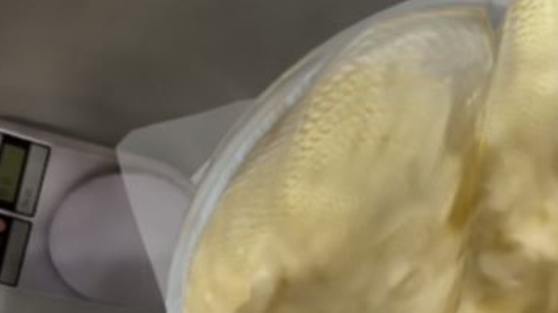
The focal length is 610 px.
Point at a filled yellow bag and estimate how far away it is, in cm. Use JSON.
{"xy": [365, 206], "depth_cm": 11.9}
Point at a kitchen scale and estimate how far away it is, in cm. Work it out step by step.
Location: (51, 220)
Endpoints: (52, 295), (84, 141)
Span in pixels = √((84 − 52)² + (295 − 141)²) = 157 px
Actual span ≈ 15.9 cm
Depth = focal length × actual span ÷ span in pixels = 610 × 15.9 ÷ 157 = 61.8 cm
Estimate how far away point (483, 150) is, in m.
0.134
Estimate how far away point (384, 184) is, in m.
0.120
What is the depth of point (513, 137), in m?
0.132
